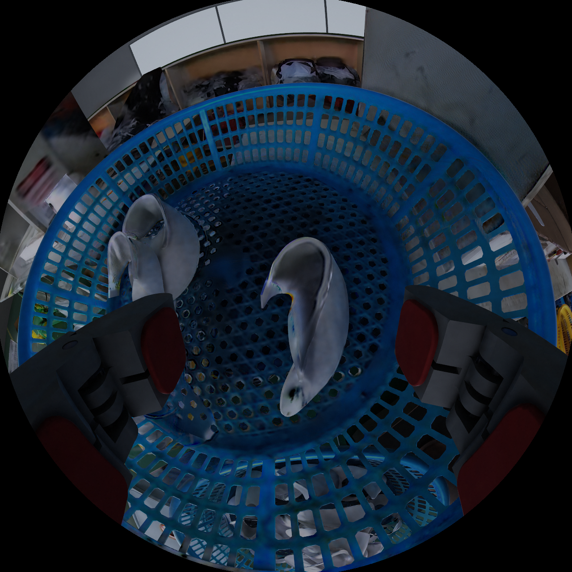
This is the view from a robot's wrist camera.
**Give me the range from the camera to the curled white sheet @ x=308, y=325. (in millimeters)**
about 129 mm

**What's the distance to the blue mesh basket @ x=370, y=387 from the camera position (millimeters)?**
about 156 mm

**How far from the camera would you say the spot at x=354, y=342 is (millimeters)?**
about 174 mm

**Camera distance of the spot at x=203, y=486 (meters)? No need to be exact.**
about 0.20 m

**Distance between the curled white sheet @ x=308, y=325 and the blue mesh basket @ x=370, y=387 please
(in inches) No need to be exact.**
about 4 in

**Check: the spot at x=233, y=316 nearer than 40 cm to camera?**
yes

